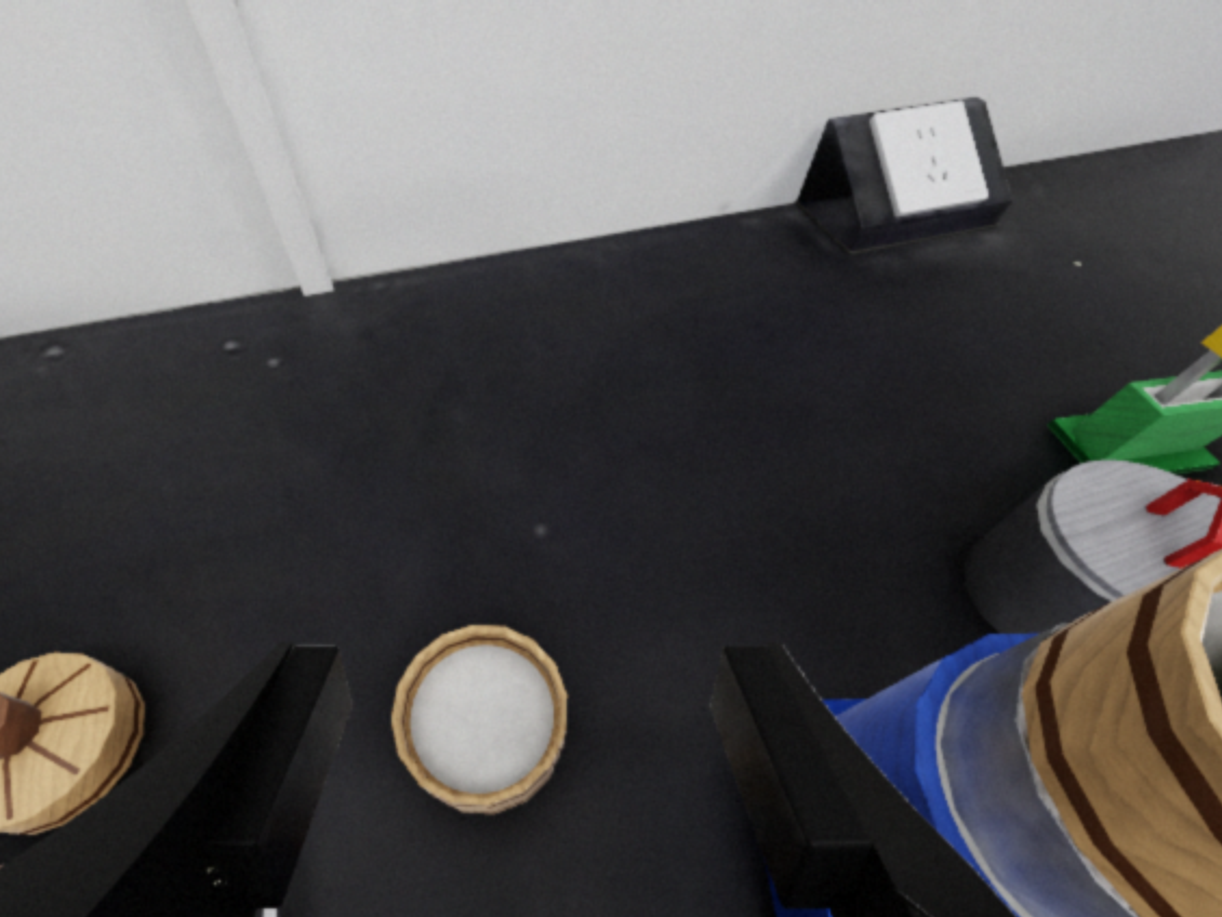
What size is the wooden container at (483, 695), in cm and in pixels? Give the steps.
Physical span ~ 7.5 cm
Edges: (479, 625), (479, 812)
Span in the image = 812 - 625 = 187 px
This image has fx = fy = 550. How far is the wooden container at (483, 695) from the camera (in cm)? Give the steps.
Depth = focal length * physical span / span in the image = 550 * 7.5 / 187 = 22.1 cm
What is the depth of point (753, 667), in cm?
11.6
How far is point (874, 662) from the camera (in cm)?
28.0
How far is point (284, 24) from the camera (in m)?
0.33
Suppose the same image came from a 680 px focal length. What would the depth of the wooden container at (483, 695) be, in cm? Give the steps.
Depth = focal length * physical span / span in the image = 680 * 7.5 / 187 = 27.3 cm
